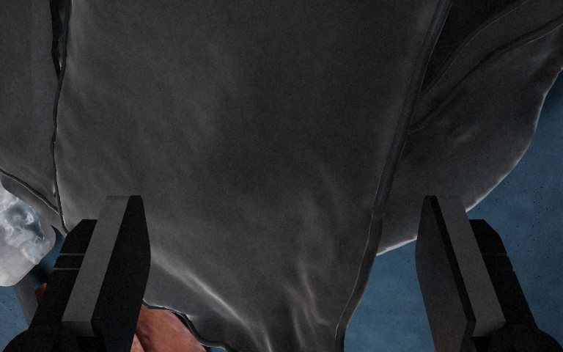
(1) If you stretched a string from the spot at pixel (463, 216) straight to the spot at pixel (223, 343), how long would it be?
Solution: 4.5 inches
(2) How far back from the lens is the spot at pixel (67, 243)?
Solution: 5.2 inches
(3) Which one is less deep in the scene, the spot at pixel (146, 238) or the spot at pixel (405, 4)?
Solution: the spot at pixel (405, 4)
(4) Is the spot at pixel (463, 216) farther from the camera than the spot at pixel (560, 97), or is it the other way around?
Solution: the spot at pixel (560, 97)
